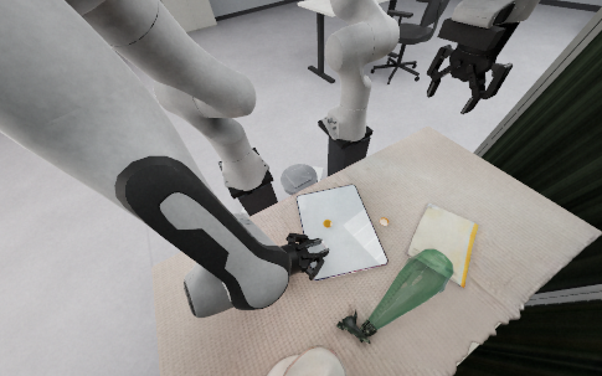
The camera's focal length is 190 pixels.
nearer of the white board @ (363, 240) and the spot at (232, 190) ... The white board @ (363, 240)
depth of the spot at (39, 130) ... 5.9 inches
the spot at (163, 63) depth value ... 13.6 inches
